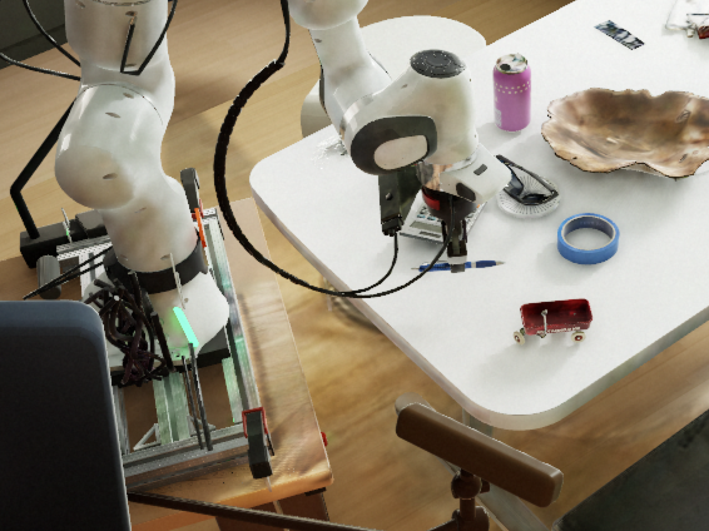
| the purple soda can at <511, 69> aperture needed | 0.06 meters. |
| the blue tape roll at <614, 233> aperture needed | 0.09 meters. |
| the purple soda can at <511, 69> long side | 0.13 meters. |
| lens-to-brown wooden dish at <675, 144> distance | 1.79 meters. |
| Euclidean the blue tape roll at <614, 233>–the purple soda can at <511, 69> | 0.36 meters. |
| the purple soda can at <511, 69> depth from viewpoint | 1.82 meters. |
